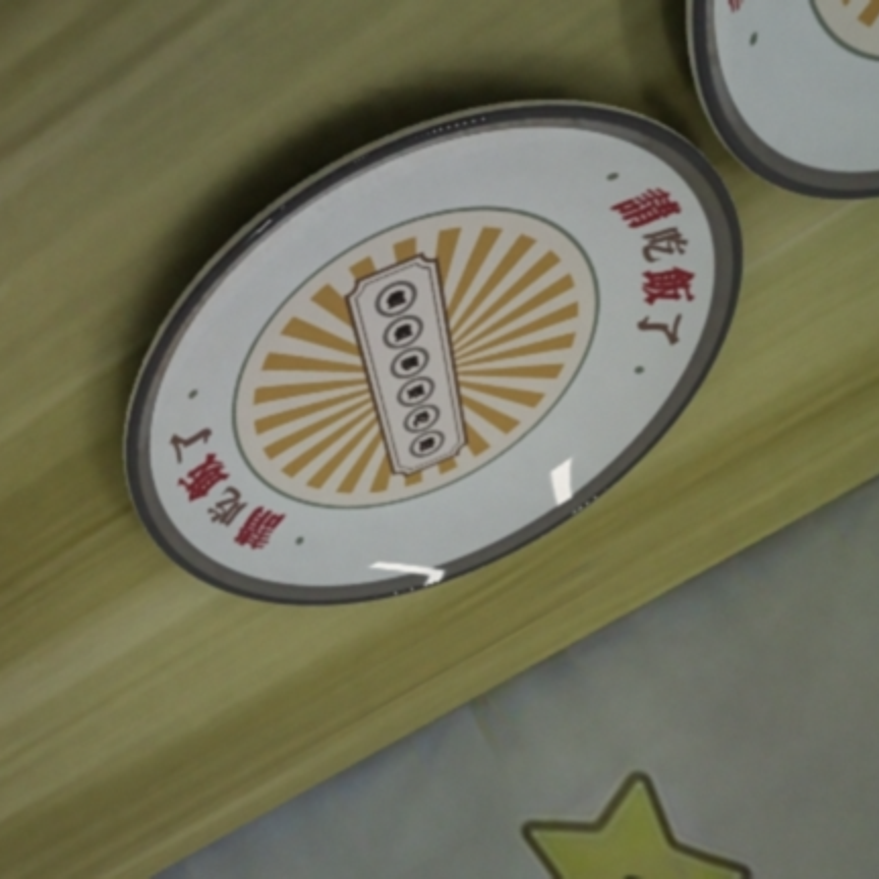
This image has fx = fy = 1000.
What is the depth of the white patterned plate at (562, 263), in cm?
25.8
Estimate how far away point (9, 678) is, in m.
0.337
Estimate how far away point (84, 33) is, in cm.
19.2
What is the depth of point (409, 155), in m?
0.217
